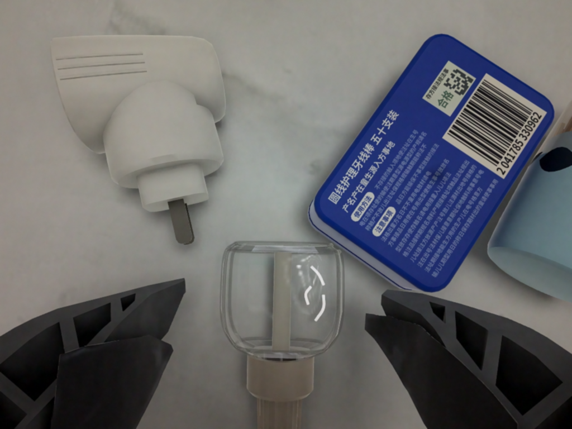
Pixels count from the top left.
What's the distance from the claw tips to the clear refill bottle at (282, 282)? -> Approx. 1.8 centimeters
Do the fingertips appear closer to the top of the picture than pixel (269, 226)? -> No
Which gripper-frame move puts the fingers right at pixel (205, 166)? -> 2.9 centimeters to the left, 3.7 centimeters up, 4.2 centimeters forward
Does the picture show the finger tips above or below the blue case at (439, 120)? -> Below
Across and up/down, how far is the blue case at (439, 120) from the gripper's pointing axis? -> 5.8 centimeters to the right, 5.5 centimeters up
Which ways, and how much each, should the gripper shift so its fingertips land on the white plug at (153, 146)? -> 4.2 centimeters to the left, 4.7 centimeters up, 2.3 centimeters forward
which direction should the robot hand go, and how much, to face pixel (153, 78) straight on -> 4.2 centimeters to the left, 6.9 centimeters up
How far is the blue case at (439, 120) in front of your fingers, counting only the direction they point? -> Approx. 3.8 centimeters
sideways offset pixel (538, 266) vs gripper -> 8.9 centimeters to the right
